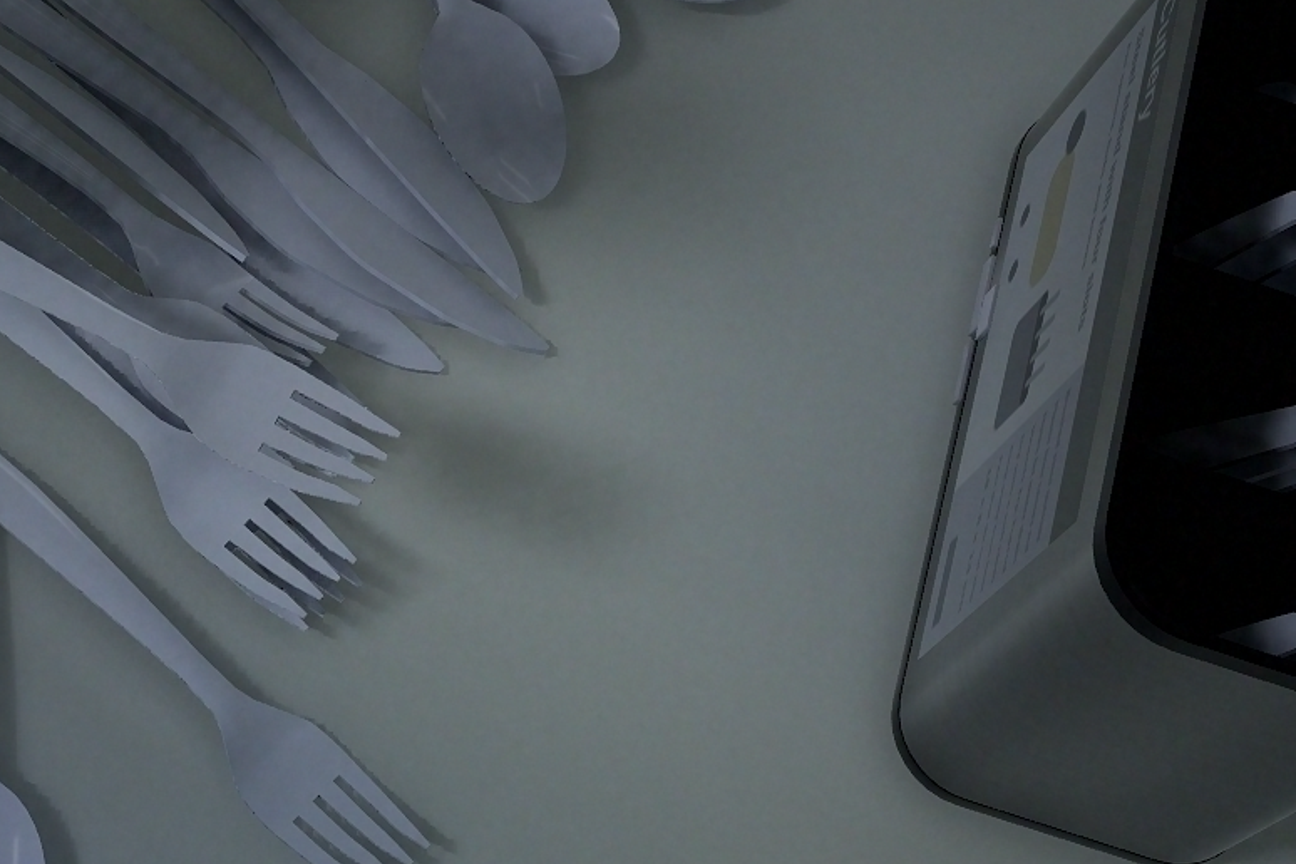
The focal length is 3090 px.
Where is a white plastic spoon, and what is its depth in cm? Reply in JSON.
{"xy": [488, 118], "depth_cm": 73.1}
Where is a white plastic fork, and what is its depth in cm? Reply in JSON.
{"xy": [293, 774], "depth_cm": 66.6}
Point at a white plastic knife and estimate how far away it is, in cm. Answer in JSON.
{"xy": [141, 171], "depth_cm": 69.7}
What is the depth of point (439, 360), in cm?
70.6
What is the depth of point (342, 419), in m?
0.69
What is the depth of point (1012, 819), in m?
0.69
